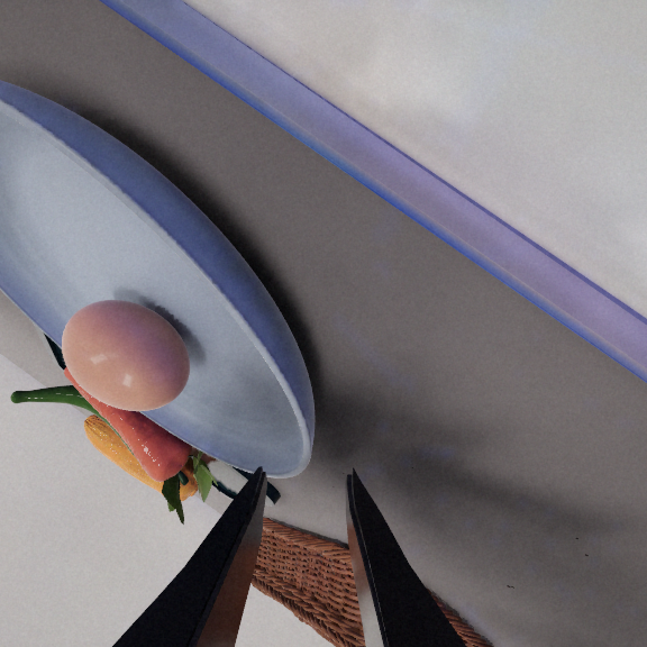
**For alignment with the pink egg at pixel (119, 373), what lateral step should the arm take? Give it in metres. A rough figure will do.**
0.07 metres left

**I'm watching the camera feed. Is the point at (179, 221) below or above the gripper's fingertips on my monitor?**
Above

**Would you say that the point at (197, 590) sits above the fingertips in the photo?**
No

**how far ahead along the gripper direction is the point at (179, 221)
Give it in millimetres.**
13 millimetres

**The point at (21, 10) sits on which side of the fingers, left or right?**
Left

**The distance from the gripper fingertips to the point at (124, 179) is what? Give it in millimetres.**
98 millimetres

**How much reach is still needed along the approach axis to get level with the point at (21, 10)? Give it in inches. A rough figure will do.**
2 inches

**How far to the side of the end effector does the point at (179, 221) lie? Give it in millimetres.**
27 millimetres left

